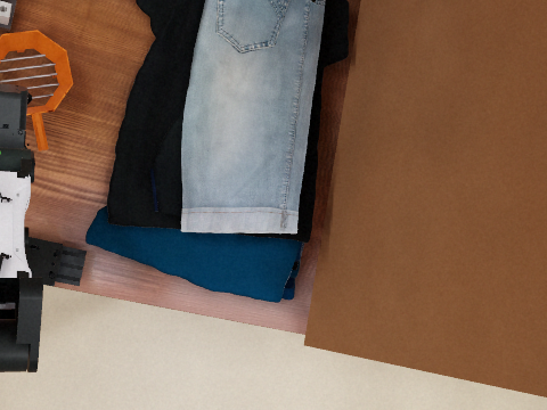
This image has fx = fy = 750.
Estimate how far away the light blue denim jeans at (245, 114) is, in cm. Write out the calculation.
Physical size: about 22.2 cm
Opposite edges: (184, 107), (309, 123)
Apparent size = sqrt((309 - 184)^2 + (123 - 107)^2) = 126 px
Distance = focal length * physical size / apparent size = 750 * 22.2 / 126 = 132.1 cm
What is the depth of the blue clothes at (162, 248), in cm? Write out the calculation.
Physical size: about 38.6 cm
Opposite edges: (85, 234), (298, 273)
Apparent size = sqrt((298 - 85)^2 + (273 - 234)^2) = 217 px
Distance = focal length * physical size / apparent size = 750 * 38.6 / 217 = 133.4 cm
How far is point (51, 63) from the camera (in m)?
1.298
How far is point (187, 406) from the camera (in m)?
2.060
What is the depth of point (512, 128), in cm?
93.8
